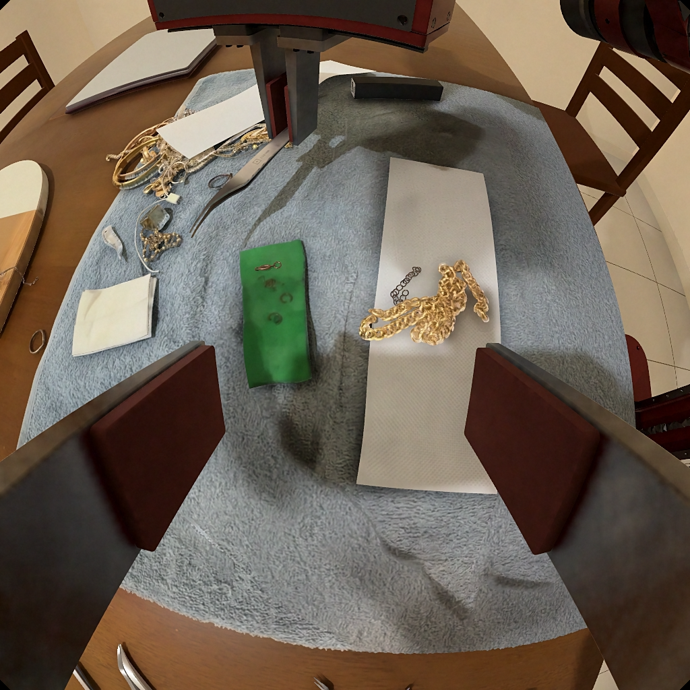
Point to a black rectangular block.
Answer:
(424,85)

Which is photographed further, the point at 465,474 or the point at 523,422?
the point at 465,474

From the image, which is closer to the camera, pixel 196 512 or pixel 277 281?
pixel 196 512

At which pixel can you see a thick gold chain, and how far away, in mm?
(445,299), 175 mm

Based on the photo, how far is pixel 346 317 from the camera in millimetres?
179

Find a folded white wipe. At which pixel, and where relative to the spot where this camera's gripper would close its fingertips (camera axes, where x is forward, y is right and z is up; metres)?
(105, 321), offset (0.091, -0.148, 0.026)

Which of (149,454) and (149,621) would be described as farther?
(149,621)

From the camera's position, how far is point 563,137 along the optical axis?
0.727 m

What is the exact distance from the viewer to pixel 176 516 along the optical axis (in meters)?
0.139

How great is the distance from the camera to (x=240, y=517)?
140mm

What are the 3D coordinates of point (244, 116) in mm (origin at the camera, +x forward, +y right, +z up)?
(239, -90, 205)

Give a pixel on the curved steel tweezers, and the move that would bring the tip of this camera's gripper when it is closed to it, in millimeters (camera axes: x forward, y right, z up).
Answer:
(240, 185), offset (86, -58, 99)

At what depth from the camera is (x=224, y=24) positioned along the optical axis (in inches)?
4.11

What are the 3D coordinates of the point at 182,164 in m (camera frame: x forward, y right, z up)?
(0.214, -0.129, 0.143)

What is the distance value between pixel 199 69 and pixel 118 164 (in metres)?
0.221

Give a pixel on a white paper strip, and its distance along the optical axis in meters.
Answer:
(236, 119), 0.236 meters

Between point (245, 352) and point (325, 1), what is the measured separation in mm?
170

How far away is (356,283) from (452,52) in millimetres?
458

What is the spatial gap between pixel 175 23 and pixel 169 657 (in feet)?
1.183

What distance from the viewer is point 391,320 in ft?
0.577

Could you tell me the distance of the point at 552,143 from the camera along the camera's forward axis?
0.852 ft

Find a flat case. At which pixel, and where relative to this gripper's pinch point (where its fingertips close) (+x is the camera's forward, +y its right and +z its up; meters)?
(180, 50), offset (0.234, -0.245, 0.450)

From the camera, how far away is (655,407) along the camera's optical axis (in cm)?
47.8
